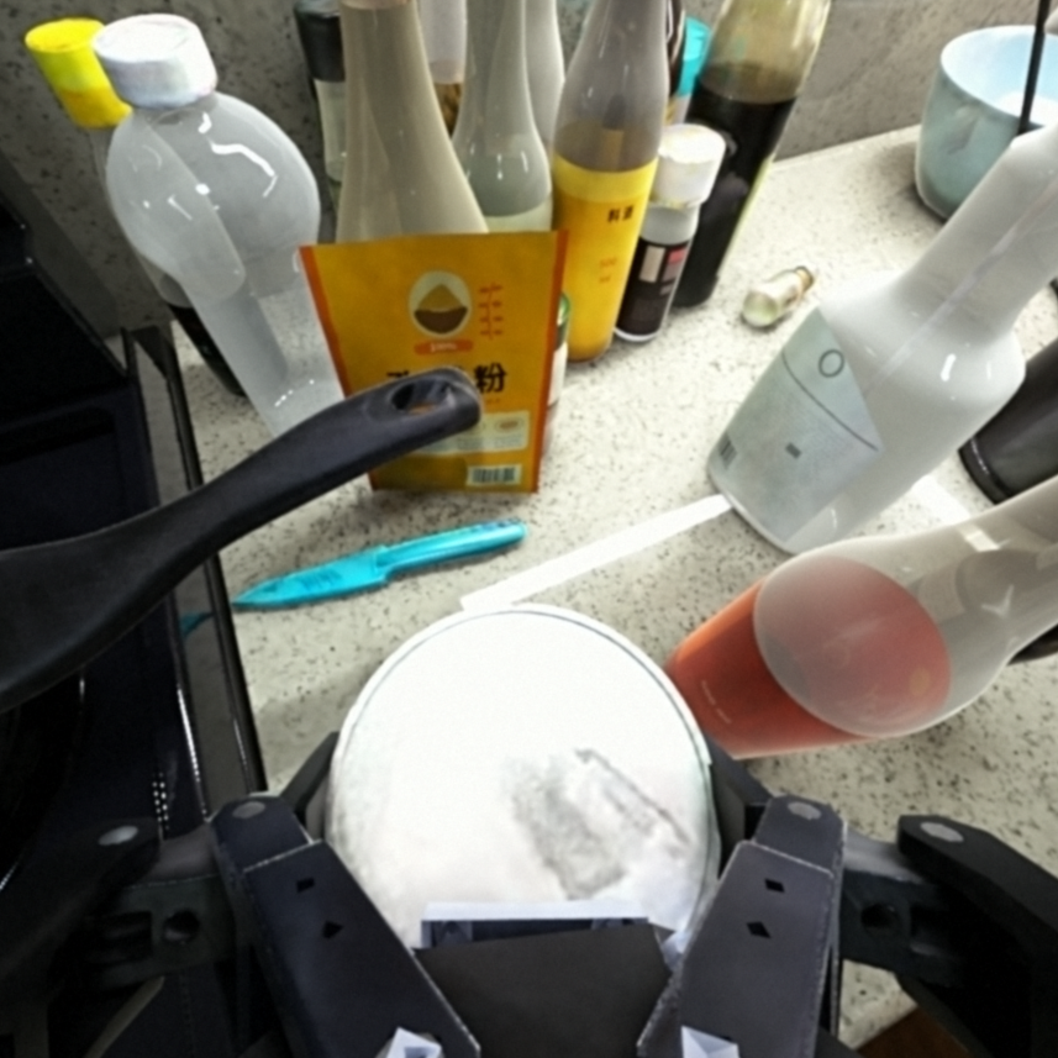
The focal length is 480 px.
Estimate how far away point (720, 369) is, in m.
0.40
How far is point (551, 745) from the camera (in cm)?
11.0
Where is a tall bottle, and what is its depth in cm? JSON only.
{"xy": [390, 184], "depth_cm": 21.0}
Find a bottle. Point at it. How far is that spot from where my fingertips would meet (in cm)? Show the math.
Where the fingertips would meet: at (515, 750), depth ≈ 14.1 cm
Bottle: at (606, 136), depth ≈ 25.8 cm
Ahead = object depth − fingertip depth = 25.8 − 14.1 = 11.7 cm
Right of the fingertips ≈ 5.3 cm
Down from the fingertips ≈ -28.2 cm
Straight-line distance = √(ahead² + right² + down²) = √(11.7² + 5.3² + (-28.2)²) = 31.0 cm
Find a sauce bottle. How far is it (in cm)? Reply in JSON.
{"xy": [885, 611], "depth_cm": 13.2}
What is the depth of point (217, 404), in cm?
37.6
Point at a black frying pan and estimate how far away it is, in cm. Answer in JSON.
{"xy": [14, 595], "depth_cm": 17.2}
